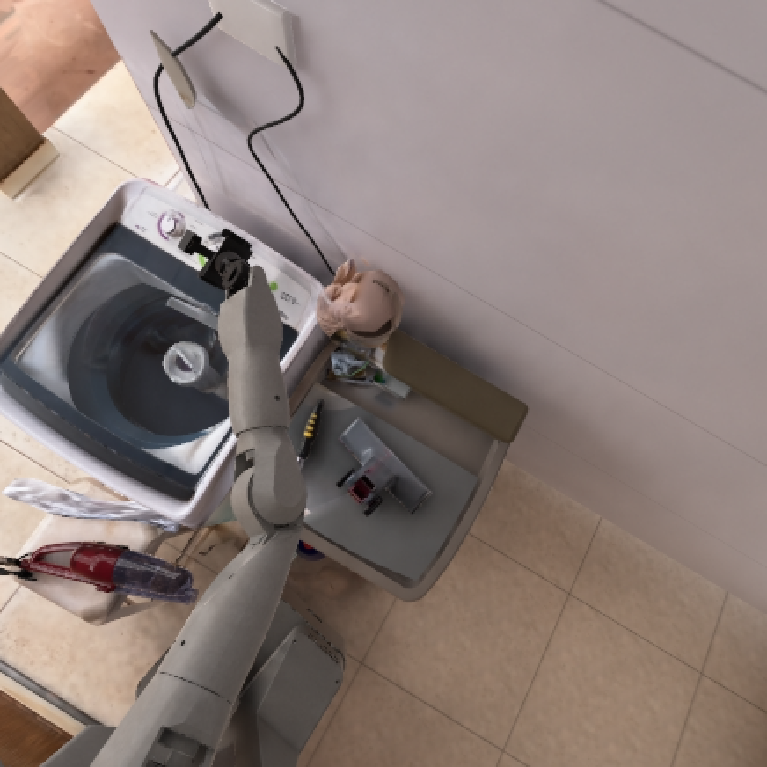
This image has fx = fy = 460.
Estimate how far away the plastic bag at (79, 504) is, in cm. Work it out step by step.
Actual size ≈ 49.9 cm
Opposite edges: (5, 488), (179, 527)
Apparent size = √((179 - 5)² + (527 - 488)²) = 178 px
Depth = focal length × actual size / apparent size = 460 × 49.9 / 178 = 129.0 cm
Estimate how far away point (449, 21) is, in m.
0.495
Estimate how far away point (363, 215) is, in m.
0.920
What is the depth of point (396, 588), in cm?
109.8
